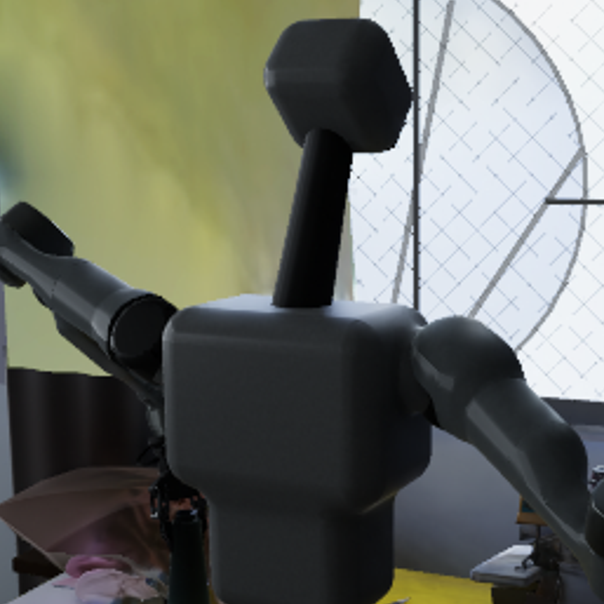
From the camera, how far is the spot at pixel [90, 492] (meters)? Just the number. 2.51
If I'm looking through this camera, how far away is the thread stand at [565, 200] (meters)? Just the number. 2.03
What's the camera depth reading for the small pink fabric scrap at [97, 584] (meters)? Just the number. 2.21
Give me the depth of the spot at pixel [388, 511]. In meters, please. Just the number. 1.49
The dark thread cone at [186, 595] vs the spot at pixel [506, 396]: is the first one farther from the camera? yes
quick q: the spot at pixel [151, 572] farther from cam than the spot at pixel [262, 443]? yes
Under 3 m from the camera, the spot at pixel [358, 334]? yes
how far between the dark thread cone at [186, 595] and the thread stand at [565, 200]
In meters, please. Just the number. 0.92
